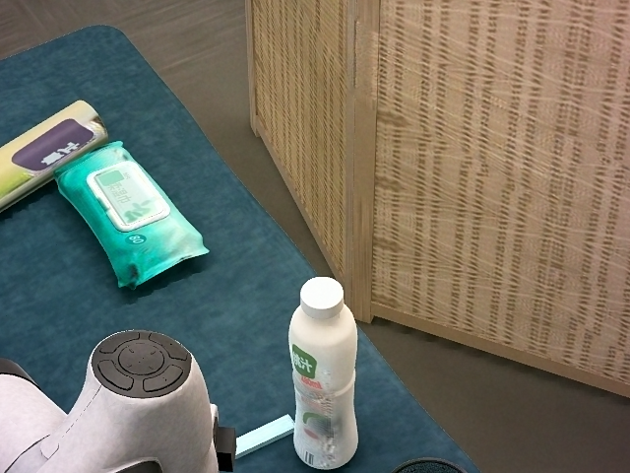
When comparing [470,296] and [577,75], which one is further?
[470,296]

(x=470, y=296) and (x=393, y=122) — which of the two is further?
(x=470, y=296)

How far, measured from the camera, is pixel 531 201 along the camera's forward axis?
248.7cm

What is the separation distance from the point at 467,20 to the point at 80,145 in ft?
1.907

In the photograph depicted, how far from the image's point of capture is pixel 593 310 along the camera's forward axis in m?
2.597

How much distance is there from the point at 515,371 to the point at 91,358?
1645 mm

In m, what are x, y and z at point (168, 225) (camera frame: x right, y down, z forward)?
(-0.161, -0.013, 1.910)

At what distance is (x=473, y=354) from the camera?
110.07 inches

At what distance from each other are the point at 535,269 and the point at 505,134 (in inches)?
10.44

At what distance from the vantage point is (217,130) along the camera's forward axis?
3169mm

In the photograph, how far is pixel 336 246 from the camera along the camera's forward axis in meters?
2.835

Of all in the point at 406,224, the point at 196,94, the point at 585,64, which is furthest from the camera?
the point at 196,94

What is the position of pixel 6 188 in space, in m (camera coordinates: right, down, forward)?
(-0.350, -0.054, 1.962)

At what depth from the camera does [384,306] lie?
2.796 metres

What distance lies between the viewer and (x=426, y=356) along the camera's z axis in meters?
2.795

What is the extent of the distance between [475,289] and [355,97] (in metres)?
0.392

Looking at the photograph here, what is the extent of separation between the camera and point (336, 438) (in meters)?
1.705

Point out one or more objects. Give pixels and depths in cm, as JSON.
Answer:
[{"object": "white bottle", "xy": [313, 364], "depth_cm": 161.5}, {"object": "small white block", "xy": [253, 440], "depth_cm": 176.0}, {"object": "dark mesh pen holder", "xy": [434, 460], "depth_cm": 162.8}, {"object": "long pale yellow cylinder", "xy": [50, 143], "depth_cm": 199.2}, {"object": "teal wet wipes pack", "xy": [120, 227], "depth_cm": 190.4}]
